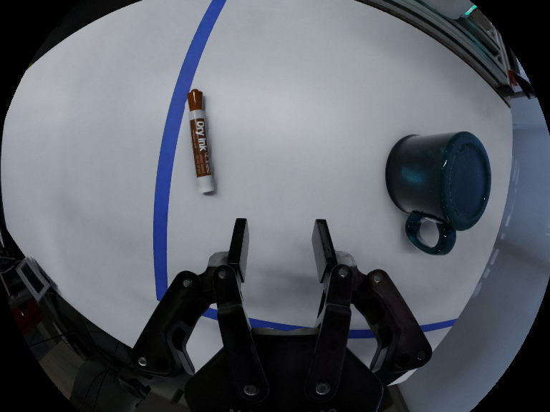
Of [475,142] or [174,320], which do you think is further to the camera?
[475,142]

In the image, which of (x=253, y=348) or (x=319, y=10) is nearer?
(x=253, y=348)

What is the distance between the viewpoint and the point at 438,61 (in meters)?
0.165

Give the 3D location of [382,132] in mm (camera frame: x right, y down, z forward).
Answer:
(127, -87, 196)

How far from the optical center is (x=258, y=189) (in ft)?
0.705

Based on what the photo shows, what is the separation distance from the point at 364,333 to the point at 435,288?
14.9 cm

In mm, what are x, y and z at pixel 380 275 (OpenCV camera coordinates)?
(55, 37, 88)

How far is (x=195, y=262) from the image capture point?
237mm

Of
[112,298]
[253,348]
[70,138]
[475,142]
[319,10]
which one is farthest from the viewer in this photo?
[112,298]

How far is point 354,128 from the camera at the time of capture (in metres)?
0.197

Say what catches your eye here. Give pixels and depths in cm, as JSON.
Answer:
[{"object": "brown marker", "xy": [203, 170], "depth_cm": 19.5}, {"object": "dark teal mug", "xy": [434, 164], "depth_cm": 12.3}]

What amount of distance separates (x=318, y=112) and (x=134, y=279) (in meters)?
0.363

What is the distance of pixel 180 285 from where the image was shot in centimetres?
8.4

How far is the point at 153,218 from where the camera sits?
8.91 inches

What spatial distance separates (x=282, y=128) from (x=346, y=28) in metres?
0.174

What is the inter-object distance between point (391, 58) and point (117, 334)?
2.490ft

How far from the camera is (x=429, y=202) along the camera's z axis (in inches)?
5.36

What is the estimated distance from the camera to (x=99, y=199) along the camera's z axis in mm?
224
